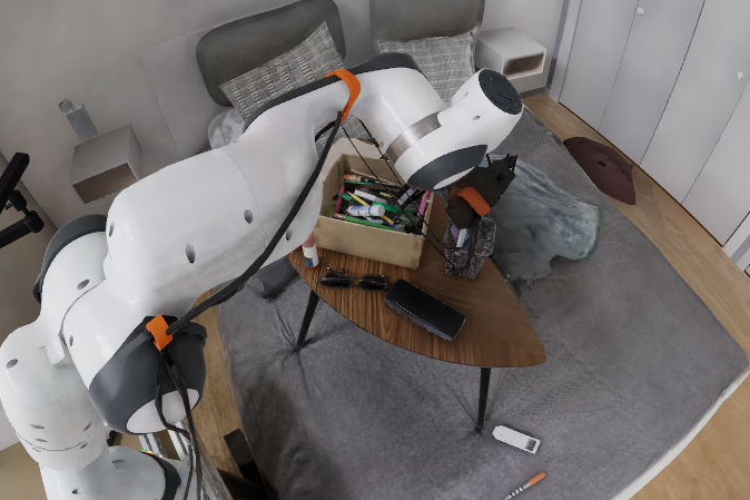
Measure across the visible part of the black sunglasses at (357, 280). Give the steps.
True size: about 14.0 cm
Opposite edges: (325, 276), (391, 286)
Size in pixels = sqrt((391 - 325)^2 + (286 - 276)^2) = 67 px
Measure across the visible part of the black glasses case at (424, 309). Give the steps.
True size: about 15.8 cm
Opposite edges: (389, 289), (460, 330)
Size in pixels = sqrt((460 - 389)^2 + (330 - 289)^2) = 82 px
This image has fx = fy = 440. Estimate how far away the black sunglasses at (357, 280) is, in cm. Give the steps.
Depth = focal length * true size / size in pixels = 440 * 14.0 / 67 = 91.9 cm
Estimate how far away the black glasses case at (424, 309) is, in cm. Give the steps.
Depth = focal length * true size / size in pixels = 440 * 15.8 / 82 = 84.8 cm
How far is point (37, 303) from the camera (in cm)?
156.1
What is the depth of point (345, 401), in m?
1.146
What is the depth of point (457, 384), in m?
1.180
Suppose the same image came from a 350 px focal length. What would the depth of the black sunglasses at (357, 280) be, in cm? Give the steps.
Depth = focal length * true size / size in pixels = 350 * 14.0 / 67 = 73.1 cm
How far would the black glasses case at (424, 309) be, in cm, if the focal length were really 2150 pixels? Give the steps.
Depth = focal length * true size / size in pixels = 2150 * 15.8 / 82 = 414.3 cm
